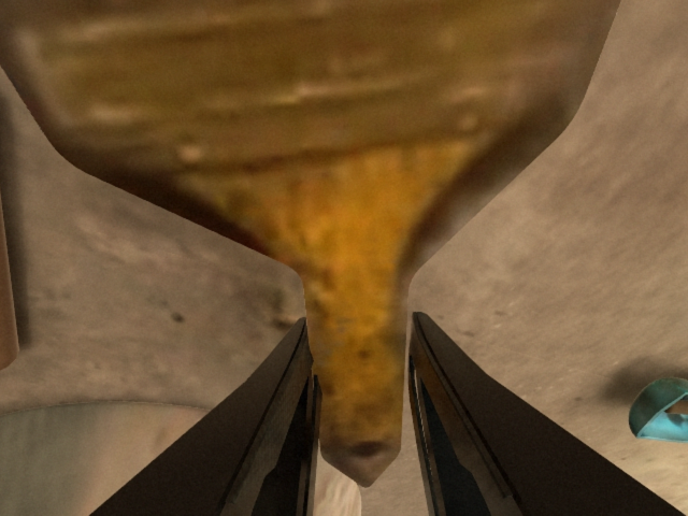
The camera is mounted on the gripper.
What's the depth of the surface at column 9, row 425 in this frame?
18.1 centimeters
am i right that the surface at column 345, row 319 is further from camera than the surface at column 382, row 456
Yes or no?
No
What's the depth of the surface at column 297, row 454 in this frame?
8.2 centimeters
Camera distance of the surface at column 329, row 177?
6.3 centimeters
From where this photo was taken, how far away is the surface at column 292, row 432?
8.5 centimeters
